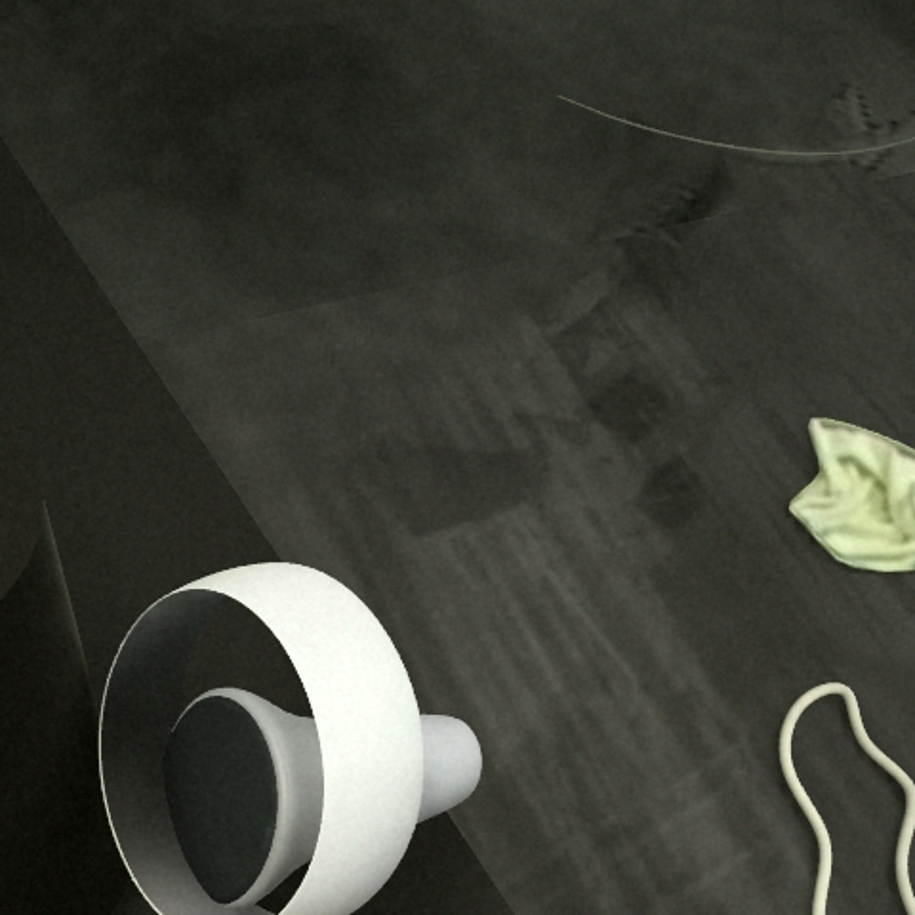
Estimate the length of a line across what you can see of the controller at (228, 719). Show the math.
Physical span ≈ 9.5 cm
Opposite edges: (141, 617), (375, 893)
Span in the image = sqrt((375 - 141)^2 + (893 - 617)^2) = 362 px
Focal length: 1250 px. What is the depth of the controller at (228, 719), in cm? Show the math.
Distance = focal length * physical span / span in the image = 1250 * 9.5 / 362 = 32.8 cm
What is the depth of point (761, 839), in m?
1.213
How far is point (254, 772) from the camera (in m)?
0.315
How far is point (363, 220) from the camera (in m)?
1.722
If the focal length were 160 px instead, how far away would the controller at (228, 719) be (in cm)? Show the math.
Distance = focal length * physical span / span in the image = 160 * 9.5 / 362 = 4.2 cm
